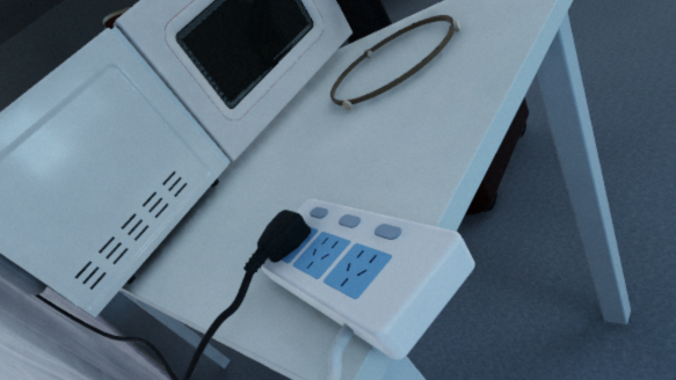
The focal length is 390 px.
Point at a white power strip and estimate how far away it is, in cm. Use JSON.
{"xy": [395, 268], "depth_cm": 23.5}
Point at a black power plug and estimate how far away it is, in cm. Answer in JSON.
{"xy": [291, 224], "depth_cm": 30.4}
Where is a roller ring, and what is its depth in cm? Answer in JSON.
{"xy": [399, 80], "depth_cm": 47.1}
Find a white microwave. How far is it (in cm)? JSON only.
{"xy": [151, 133], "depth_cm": 55.2}
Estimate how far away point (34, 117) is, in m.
0.465
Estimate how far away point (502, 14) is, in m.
0.446
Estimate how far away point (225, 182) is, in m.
0.630
